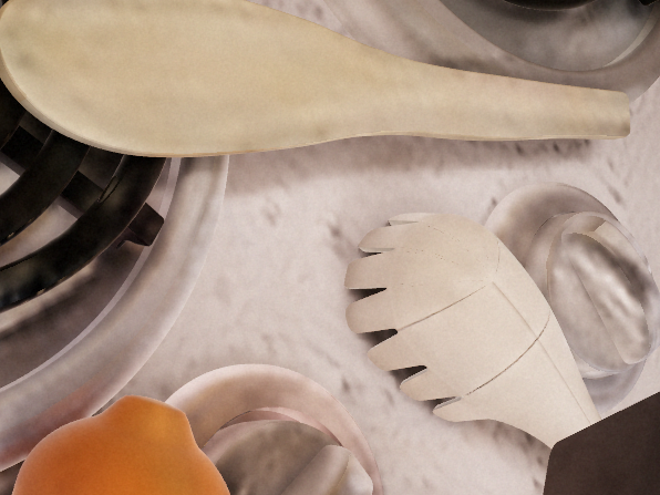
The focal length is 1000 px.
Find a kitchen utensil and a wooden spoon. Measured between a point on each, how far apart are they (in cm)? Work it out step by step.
Kitchen utensil: pixel (527, 368), depth ≈ 18.6 cm
Wooden spoon: pixel (75, 48), depth ≈ 14.9 cm
Offset in the image plane ≈ 9.4 cm
Depth offset = 18.6 - 14.9 = 3.7 cm
Straight-line distance = √(offset in the image plane² + depth offset²) = √(9.4² + 3.7²) = 10.1 cm
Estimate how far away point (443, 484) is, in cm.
20.1
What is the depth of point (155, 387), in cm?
17.2
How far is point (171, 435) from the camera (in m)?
0.140
